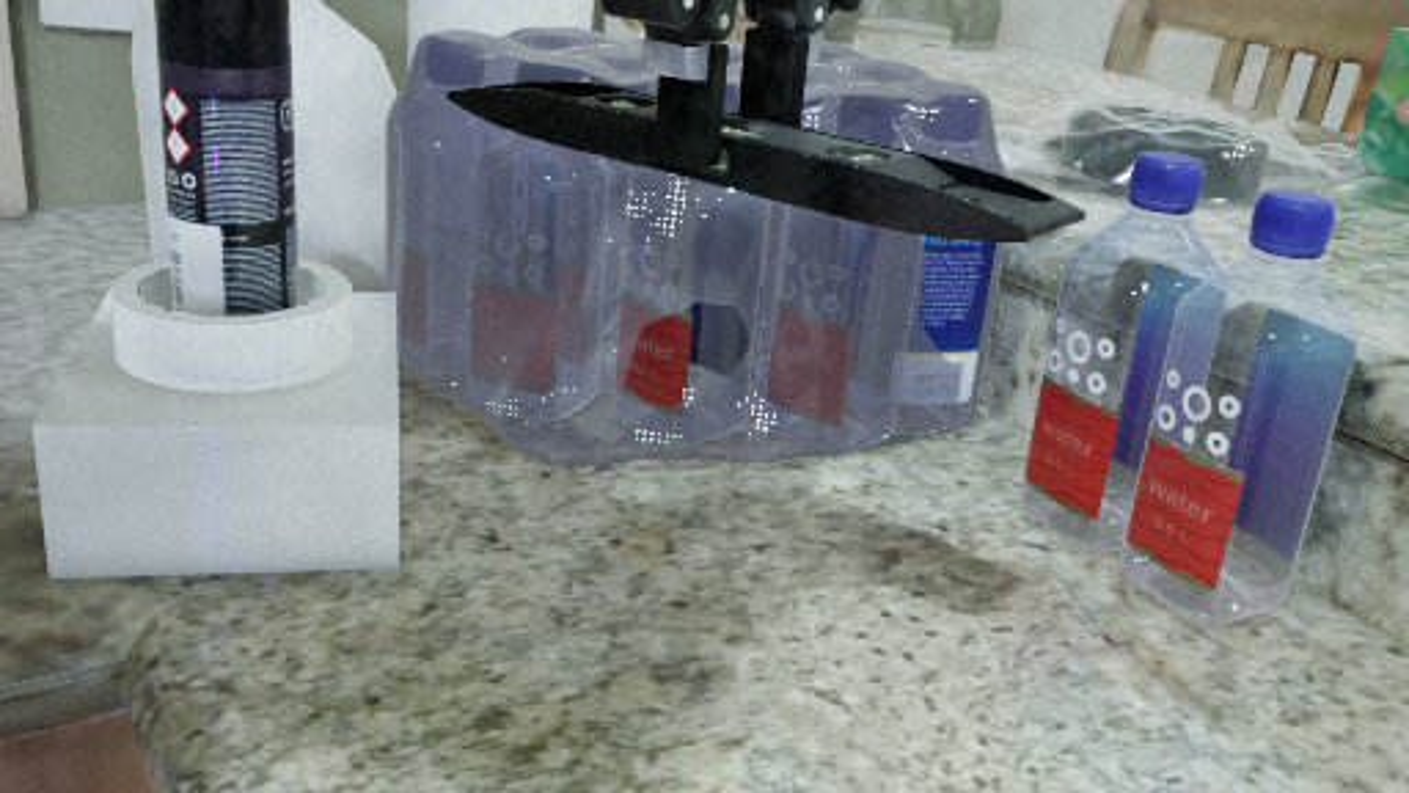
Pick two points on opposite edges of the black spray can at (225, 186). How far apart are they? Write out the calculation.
True size ≈ 5.1 cm
Opposite edges: (165, 188), (294, 184)
Size in the image = √((294 − 165)² + (188 − 184)²) = 129 px
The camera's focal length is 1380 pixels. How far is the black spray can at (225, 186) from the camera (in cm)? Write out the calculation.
Depth = focal length × true size / size in the image = 1380 × 5.1 / 129 = 54.6 cm
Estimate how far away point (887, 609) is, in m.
0.581
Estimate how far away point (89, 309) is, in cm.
82.1
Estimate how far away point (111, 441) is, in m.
0.530
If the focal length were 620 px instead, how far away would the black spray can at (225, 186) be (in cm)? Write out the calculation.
Depth = focal length × true size / size in the image = 620 × 5.1 / 129 = 24.5 cm
